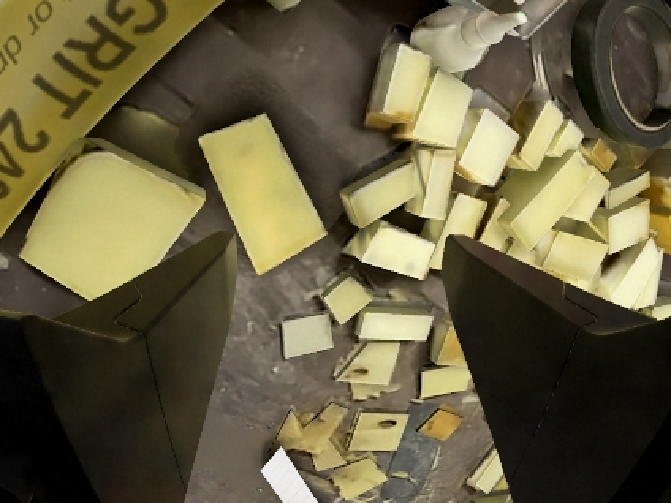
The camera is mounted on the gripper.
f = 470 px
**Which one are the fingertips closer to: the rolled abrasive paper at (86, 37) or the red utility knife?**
The rolled abrasive paper.

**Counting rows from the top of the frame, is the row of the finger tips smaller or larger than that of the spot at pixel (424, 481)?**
Smaller.

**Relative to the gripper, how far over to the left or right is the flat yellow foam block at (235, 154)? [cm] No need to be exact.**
Left by 4cm.

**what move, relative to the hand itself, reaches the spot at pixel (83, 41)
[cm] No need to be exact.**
Left by 9cm / up by 5cm / forward by 6cm.

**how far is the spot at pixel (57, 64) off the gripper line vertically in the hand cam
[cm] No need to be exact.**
Up by 4cm.

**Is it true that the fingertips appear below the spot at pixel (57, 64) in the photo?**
Yes.

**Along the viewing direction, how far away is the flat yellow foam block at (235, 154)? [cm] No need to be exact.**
21cm.

